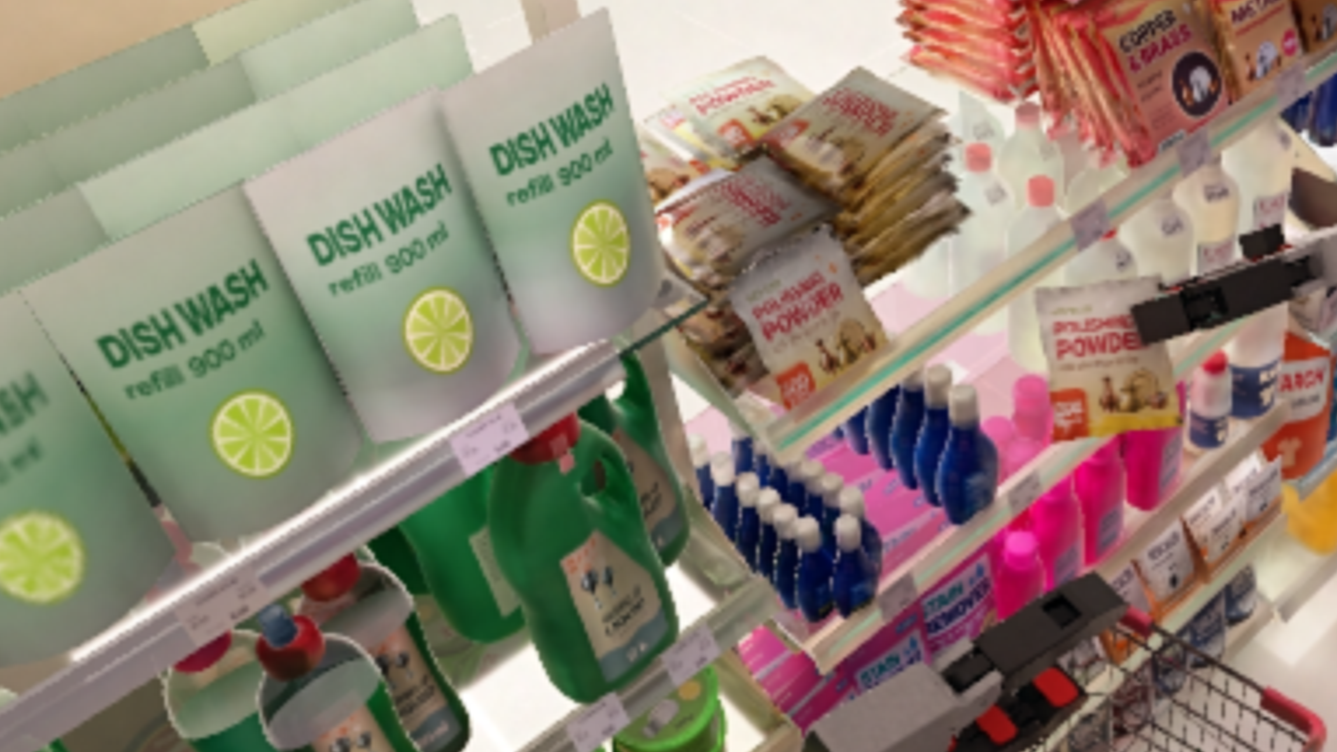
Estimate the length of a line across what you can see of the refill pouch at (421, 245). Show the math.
Physical size ≈ 29.7 cm
Endpoints: (303, 25), (498, 387)
Size in pixels = sqrt((498 - 303)^2 + (387 - 25)^2) = 411 px
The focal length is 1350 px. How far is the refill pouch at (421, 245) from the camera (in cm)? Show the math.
Distance = focal length * physical size / size in pixels = 1350 * 29.7 / 411 = 97.6 cm
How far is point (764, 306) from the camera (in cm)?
120.0
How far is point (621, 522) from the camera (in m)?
1.124
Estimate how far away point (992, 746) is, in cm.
110.5
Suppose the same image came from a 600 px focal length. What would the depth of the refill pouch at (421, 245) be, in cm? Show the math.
Distance = focal length * physical size / size in pixels = 600 * 29.7 / 411 = 43.4 cm
